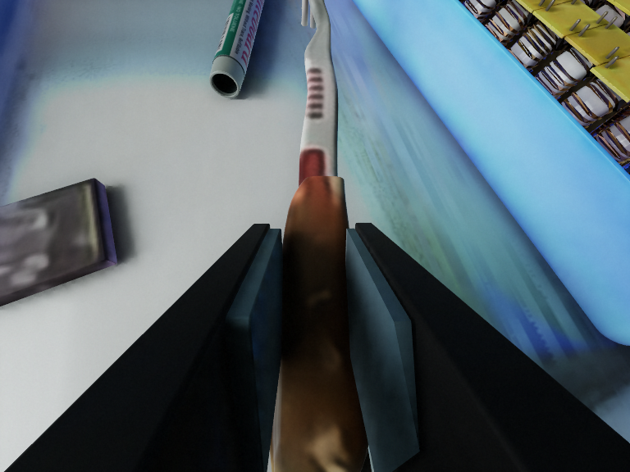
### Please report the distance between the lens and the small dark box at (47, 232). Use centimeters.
10.1 cm.

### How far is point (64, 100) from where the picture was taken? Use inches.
5.4 in.

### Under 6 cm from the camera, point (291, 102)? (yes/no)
No.

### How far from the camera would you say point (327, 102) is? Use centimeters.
8.6 cm.

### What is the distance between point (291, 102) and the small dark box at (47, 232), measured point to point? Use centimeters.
12.1 cm.

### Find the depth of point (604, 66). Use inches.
3.8 in.

